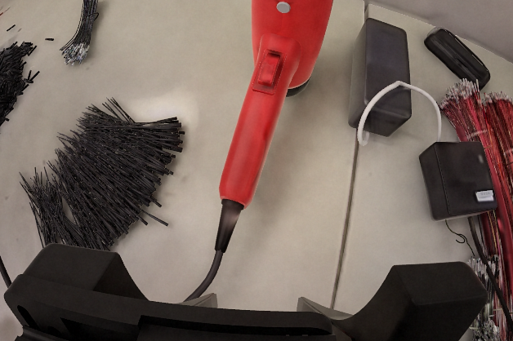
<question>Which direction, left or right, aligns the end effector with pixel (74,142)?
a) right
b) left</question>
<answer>b)</answer>
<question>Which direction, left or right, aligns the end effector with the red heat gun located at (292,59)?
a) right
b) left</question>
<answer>a)</answer>
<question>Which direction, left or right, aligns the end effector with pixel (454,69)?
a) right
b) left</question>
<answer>a)</answer>
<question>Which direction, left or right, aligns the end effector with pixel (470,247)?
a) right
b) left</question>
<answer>a)</answer>
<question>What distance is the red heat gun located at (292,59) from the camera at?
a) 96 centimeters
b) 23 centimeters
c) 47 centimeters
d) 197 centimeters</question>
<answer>b)</answer>
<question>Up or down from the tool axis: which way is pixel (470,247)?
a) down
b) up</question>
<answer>a)</answer>
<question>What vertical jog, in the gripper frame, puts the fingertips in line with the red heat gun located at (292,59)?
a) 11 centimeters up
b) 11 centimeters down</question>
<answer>a)</answer>
